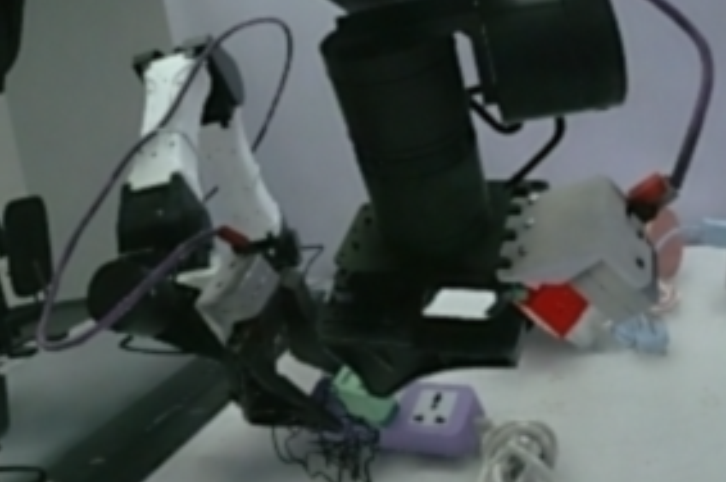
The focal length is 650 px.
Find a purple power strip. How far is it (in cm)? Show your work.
Position in the image: (419, 419)
Opposite edges: (397, 412), (489, 424)
Size in the image = √((489 - 397)² + (424 - 412)²) = 93 px
Physical size ≈ 7.6 cm
Distance = focal length · physical size / size in the image = 650 · 7.6 / 93 = 53.1 cm
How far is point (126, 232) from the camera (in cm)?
57.3
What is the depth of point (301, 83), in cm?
115.5
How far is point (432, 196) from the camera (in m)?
0.27
